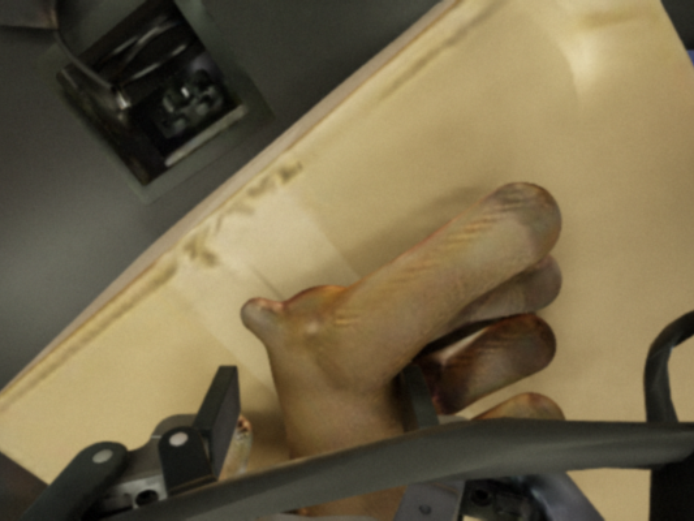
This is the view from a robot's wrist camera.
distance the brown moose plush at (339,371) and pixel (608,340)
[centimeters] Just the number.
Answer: 13.8
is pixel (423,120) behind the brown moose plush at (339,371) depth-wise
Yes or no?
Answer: Yes.
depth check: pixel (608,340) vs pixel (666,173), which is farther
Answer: pixel (608,340)
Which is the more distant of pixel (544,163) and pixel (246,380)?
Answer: pixel (246,380)
